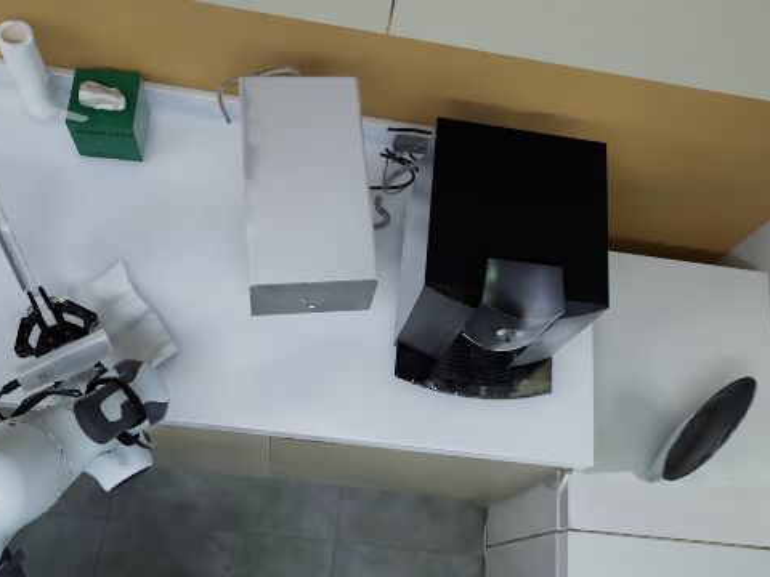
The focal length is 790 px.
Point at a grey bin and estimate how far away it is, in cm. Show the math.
Location: (676, 460)
Edge pixels: (655, 482), (756, 381)
Size in the image = √((756 - 655)² + (482 - 381)²) = 143 px
True size ≈ 26.9 cm
Depth = focal length × true size / size in the image = 790 × 26.9 / 143 = 148.6 cm
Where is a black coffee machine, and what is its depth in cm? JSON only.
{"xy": [507, 241], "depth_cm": 120.1}
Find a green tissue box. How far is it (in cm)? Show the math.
Location: (121, 109)
Edge pixels: (46, 108), (148, 118)
Size in the image = √((148 - 46)² + (118 - 108)²) = 102 px
True size ≈ 17.9 cm
Depth = focal length × true size / size in the image = 790 × 17.9 / 102 = 138.6 cm
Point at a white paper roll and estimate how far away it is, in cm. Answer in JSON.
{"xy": [39, 85], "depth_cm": 140.2}
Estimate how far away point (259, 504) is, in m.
2.12
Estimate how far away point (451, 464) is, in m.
1.60
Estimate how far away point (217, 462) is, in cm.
182.0
